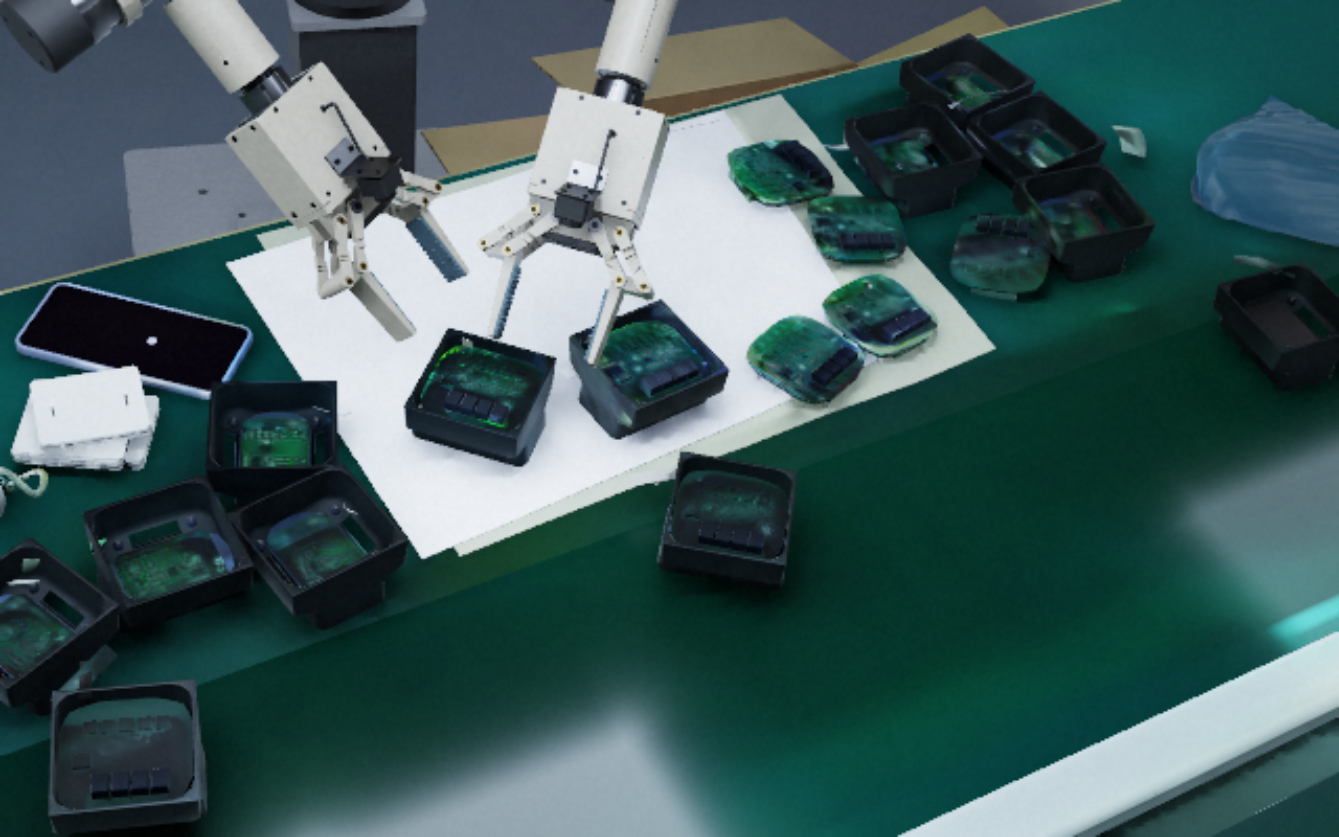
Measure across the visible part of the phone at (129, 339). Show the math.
True size ≈ 16.8 cm
Endpoints: (31, 315), (238, 366)
Size in the image = √((238 − 31)² + (366 − 315)²) = 213 px
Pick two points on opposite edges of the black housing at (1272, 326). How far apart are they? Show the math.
True size ≈ 9.1 cm
Endpoints: (1246, 353), (1321, 278)
Size in the image = √((1321 − 1246)² + (353 − 278)²) = 106 px
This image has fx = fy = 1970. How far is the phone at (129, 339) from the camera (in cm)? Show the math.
Distance = focal length × true size ÷ size in the image = 1970 × 16.8 ÷ 213 = 155.4 cm
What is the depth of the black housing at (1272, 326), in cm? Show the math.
Distance = focal length × true size ÷ size in the image = 1970 × 9.1 ÷ 106 = 169.1 cm
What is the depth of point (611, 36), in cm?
142.5
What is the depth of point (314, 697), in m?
1.308
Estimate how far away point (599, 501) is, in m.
1.455
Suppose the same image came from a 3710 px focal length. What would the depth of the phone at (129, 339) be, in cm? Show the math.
Distance = focal length × true size ÷ size in the image = 3710 × 16.8 ÷ 213 = 292.6 cm
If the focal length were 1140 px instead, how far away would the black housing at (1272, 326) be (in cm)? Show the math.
Distance = focal length × true size ÷ size in the image = 1140 × 9.1 ÷ 106 = 97.9 cm
